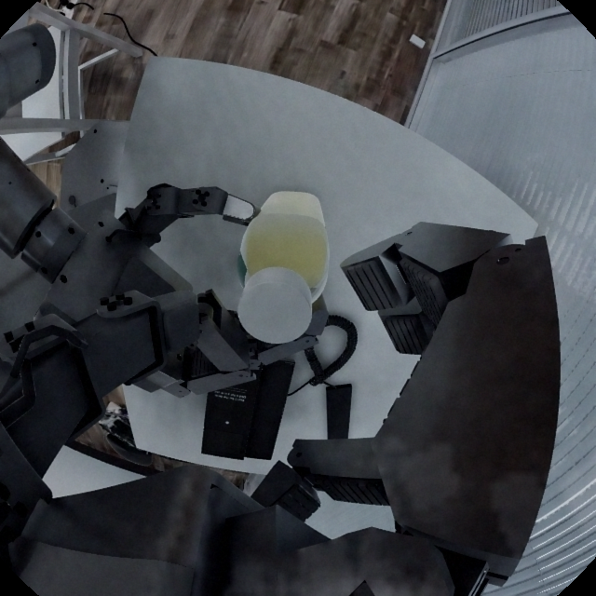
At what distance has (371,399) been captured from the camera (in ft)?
1.58

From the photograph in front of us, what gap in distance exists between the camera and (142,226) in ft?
0.61

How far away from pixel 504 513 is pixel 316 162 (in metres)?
0.31

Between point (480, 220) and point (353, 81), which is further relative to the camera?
point (353, 81)

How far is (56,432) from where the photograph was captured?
0.05m

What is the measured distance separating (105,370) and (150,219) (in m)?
0.14

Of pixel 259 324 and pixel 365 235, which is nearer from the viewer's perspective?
pixel 259 324

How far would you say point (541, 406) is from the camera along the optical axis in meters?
0.02

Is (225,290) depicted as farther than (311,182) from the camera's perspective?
Yes

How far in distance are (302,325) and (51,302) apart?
0.13 m

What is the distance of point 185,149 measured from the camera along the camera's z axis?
9.97 inches

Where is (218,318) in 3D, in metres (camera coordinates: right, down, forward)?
(-0.047, 0.012, 0.155)

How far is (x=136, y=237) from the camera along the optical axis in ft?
0.60

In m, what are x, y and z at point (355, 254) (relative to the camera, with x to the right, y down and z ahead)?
(0.024, -0.018, 0.113)

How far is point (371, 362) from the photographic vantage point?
1.414 ft

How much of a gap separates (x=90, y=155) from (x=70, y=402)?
775mm

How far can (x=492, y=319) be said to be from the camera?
3.2 centimetres
